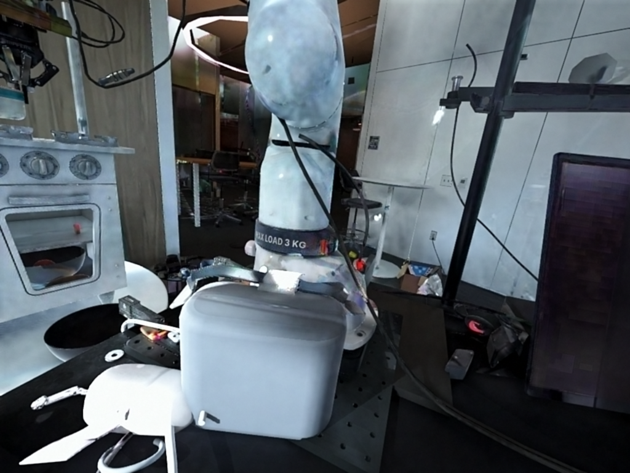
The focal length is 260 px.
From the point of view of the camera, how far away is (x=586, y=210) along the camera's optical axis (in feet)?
1.128

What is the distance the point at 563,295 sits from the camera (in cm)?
34.3

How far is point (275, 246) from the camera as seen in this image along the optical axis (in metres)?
0.366

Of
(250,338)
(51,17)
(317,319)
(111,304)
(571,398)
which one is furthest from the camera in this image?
(111,304)

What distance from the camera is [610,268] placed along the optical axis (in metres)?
0.339

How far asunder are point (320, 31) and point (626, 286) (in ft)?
1.588

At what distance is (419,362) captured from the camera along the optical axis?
0.388 meters

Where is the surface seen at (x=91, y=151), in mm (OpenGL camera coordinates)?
(-531, 201, -615)

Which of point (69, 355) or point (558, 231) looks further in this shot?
point (69, 355)

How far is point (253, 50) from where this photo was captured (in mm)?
248

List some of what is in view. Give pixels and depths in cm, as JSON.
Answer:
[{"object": "white rounded gadget", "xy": [129, 394], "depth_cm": 26.1}, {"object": "grey rounded box", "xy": [275, 338], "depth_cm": 23.3}]

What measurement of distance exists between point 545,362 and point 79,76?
123.3 cm

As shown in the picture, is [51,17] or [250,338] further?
[51,17]

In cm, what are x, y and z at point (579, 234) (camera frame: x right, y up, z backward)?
(35.1, 0.2, -34.4)

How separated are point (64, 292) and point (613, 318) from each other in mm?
1050

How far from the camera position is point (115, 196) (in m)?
0.674

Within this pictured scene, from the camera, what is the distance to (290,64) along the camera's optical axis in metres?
0.242

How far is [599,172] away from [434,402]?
37.0 centimetres
